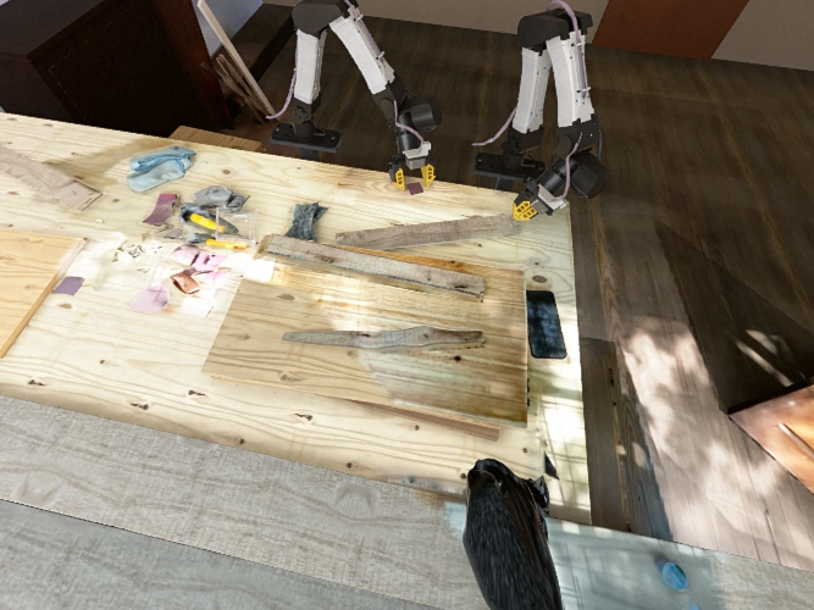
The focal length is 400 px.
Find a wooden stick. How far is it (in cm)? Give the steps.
Pixel: (452, 337)
Opposite edges: (290, 341), (483, 334)
Span in the image = sqrt((483 - 290)**2 + (341 - 334)**2) = 193 px
True span ~ 37.2 cm
Depth = focal length * true span / span in the image = 400 * 37.2 / 193 = 77.1 cm
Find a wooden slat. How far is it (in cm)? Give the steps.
Pixel: (321, 254)
Opposite edges: (270, 243), (484, 287)
Span in the image = sqrt((484 - 270)**2 + (287 - 243)**2) = 218 px
True span ~ 47.4 cm
Depth = focal length * true span / span in the image = 400 * 47.4 / 218 = 87.0 cm
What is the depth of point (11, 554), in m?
0.59
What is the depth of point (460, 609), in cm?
56.9
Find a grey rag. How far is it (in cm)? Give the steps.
Pixel: (217, 195)
Opposite edges: (193, 197), (244, 197)
Span in the image = 244 - 193 = 51 px
True span ~ 13.9 cm
Depth = focal length * true span / span in the image = 400 * 13.9 / 51 = 109.0 cm
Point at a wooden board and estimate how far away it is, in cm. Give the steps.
Pixel: (476, 375)
Opposite edges: (231, 301), (526, 350)
Span in the image = sqrt((526 - 231)**2 + (350 - 301)**2) = 299 px
True span ~ 59.8 cm
Depth = focal length * true span / span in the image = 400 * 59.8 / 299 = 80.0 cm
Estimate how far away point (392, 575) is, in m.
0.59
